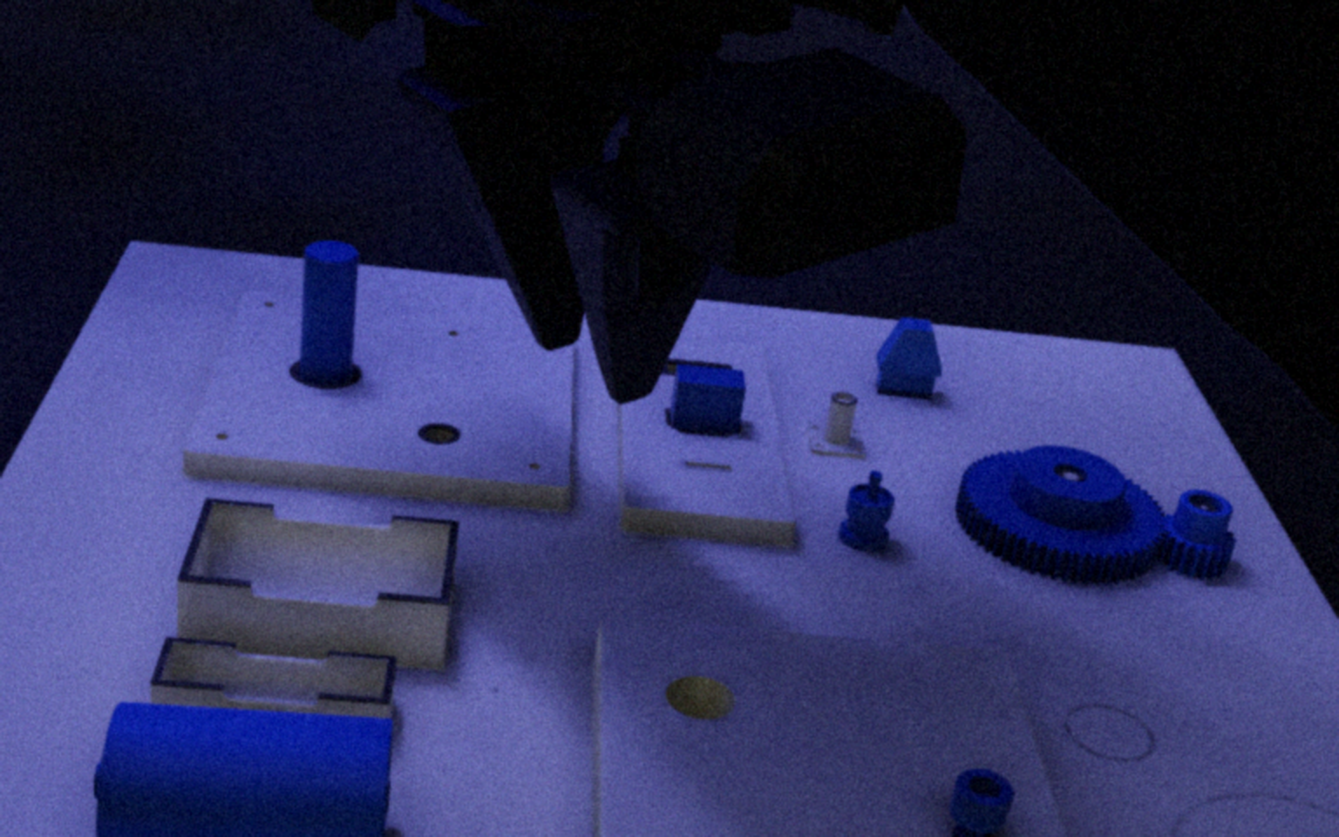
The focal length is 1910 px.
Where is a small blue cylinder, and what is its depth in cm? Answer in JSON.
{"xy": [978, 796], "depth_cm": 42.2}
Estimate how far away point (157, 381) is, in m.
0.590
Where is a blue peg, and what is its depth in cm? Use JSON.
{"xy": [328, 314], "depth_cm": 57.2}
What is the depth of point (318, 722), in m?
0.401
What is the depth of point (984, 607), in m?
0.536
